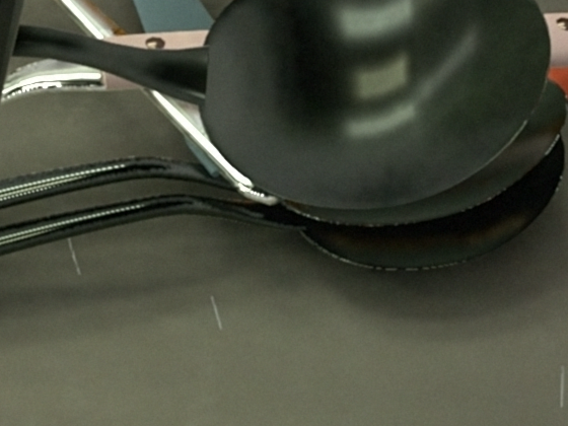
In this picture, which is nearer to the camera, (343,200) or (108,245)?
(343,200)

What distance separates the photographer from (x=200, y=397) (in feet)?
1.581

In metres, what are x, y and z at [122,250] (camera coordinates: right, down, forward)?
(-0.030, 0.007, 0.507)

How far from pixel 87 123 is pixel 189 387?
7.2 centimetres

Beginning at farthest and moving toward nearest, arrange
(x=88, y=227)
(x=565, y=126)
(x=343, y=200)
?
1. (x=565, y=126)
2. (x=88, y=227)
3. (x=343, y=200)

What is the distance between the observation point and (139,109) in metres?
0.535

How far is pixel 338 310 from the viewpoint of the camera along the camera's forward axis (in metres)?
0.498

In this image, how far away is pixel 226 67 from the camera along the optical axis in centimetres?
39.4

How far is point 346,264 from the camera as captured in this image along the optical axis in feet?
1.661

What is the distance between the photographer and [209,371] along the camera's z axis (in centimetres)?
48.6

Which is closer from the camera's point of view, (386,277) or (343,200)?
(343,200)

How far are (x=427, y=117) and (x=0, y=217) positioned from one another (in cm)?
14.3

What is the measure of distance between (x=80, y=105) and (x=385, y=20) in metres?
0.145

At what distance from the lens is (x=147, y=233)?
0.510m

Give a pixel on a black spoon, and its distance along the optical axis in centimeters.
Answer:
[377, 89], 39.6 centimeters

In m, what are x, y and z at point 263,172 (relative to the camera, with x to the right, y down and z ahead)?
(-0.003, -0.006, 0.382)

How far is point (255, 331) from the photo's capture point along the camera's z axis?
1.620 feet
